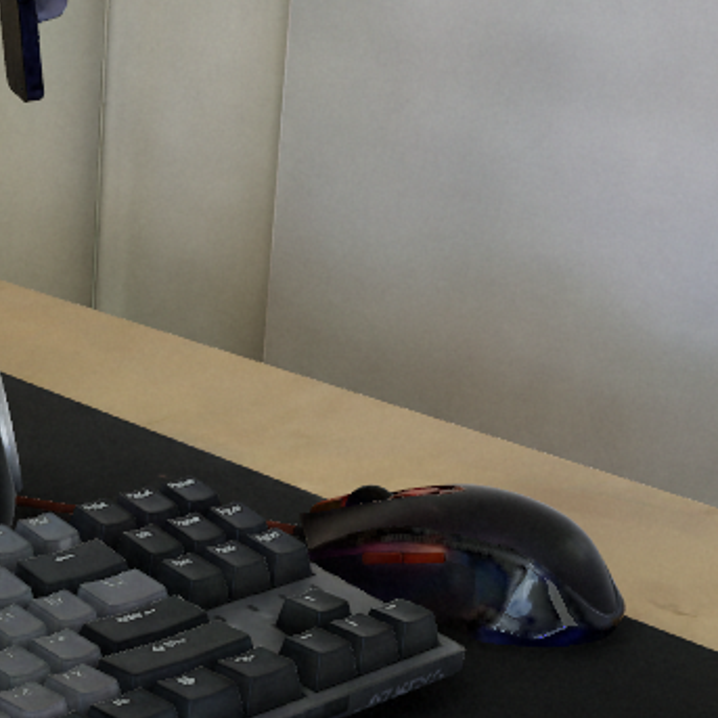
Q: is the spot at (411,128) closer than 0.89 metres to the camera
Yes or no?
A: No.
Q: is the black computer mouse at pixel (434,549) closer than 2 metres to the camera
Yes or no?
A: Yes.
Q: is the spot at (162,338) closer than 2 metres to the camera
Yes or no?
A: Yes.
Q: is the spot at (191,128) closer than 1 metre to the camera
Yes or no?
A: No.
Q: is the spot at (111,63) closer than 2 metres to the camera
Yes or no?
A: Yes.
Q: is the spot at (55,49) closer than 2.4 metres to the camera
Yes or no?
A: Yes.
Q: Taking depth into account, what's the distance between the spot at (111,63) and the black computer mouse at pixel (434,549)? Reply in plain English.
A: Roughly 0.94 metres.
